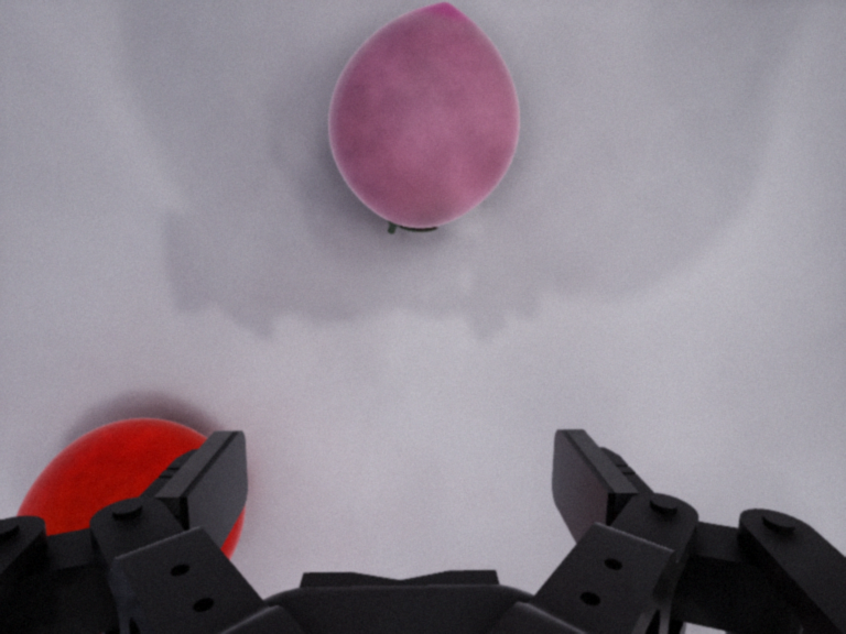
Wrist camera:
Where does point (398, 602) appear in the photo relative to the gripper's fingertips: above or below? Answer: In the photo, point (398, 602) is below the gripper's fingertips.
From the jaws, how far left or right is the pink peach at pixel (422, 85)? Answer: Around 0.006 metres right.
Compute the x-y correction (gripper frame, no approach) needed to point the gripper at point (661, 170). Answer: Move the gripper 0.105 metres right and 0.087 metres up.
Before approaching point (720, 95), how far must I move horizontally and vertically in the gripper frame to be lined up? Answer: Move 0.125 metres right and 0.115 metres up.
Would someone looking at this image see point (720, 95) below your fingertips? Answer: No.
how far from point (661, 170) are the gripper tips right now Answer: 0.154 metres.
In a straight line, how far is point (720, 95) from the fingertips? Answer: The fingertips are 0.183 metres from point (720, 95).
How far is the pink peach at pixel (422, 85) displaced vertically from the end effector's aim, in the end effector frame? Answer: Should be 0.103 metres up.
